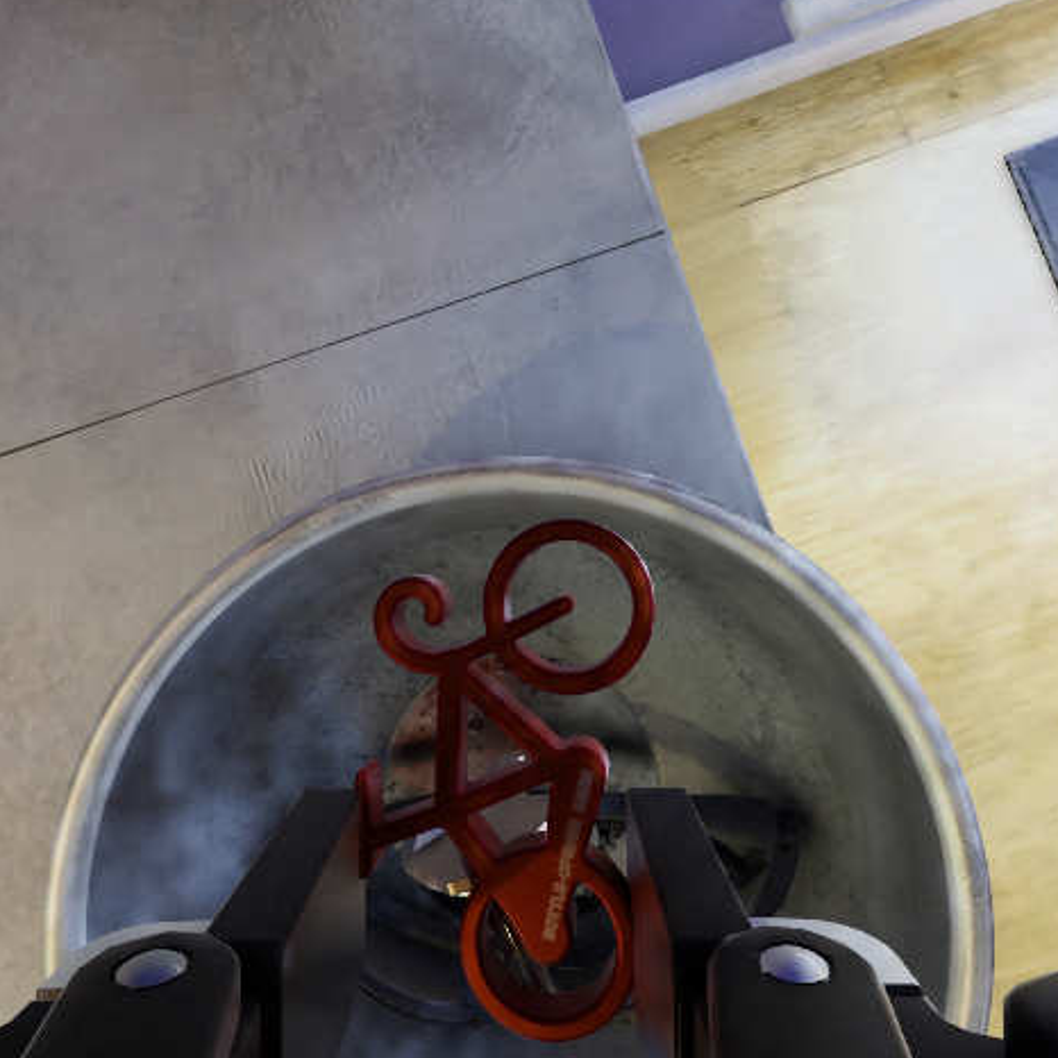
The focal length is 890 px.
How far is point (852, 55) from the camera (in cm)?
102.3
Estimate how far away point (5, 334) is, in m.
0.268
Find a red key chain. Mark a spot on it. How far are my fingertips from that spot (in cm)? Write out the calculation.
Where the fingertips would meet: pixel (495, 876), depth ≈ 10.6 cm
Red key chain: pixel (511, 868), depth ≈ 9.9 cm
Forward = object depth − fingertip depth = 9.9 − 10.6 = -0.7 cm
Right of the fingertips ≈ 0.2 cm
Down from the fingertips ≈ -0.4 cm
Straight-line distance = √(forward² + right² + down²) = √((-0.7)² + 0.2² + (-0.4)²) = 0.8 cm
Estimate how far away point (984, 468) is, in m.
1.018
